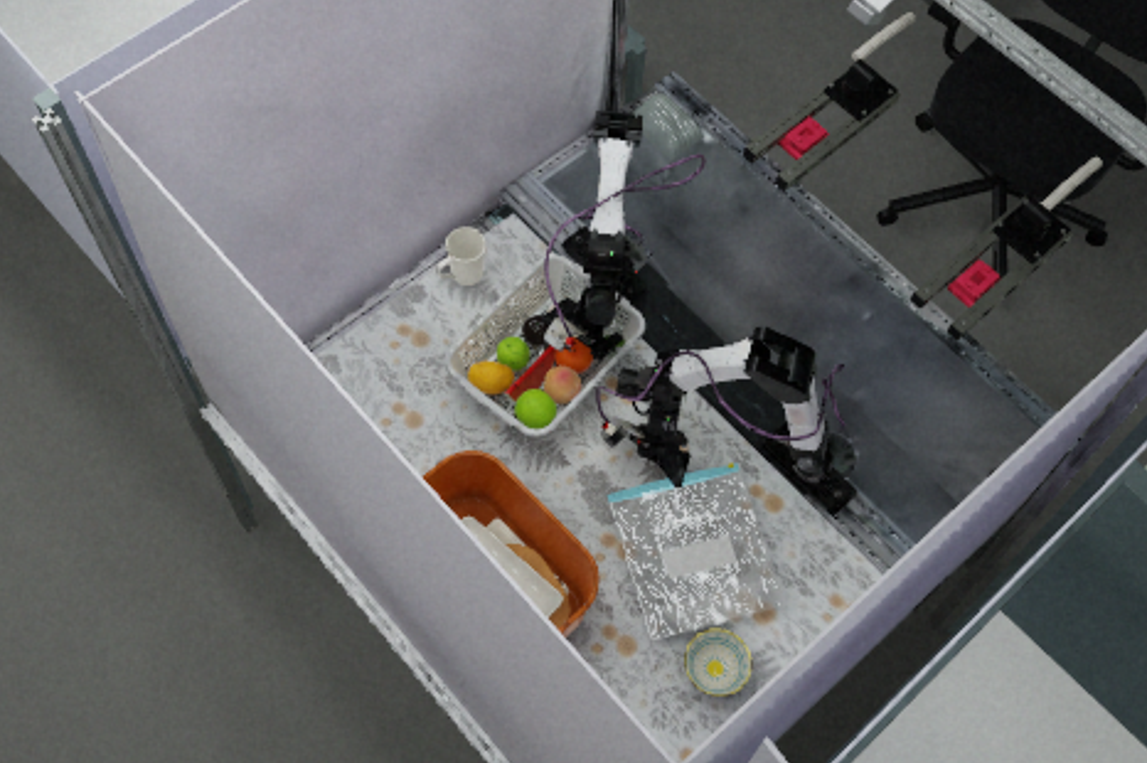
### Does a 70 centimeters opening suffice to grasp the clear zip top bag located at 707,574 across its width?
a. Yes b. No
a.

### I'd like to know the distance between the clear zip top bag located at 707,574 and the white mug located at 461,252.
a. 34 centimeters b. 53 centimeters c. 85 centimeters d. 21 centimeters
c.

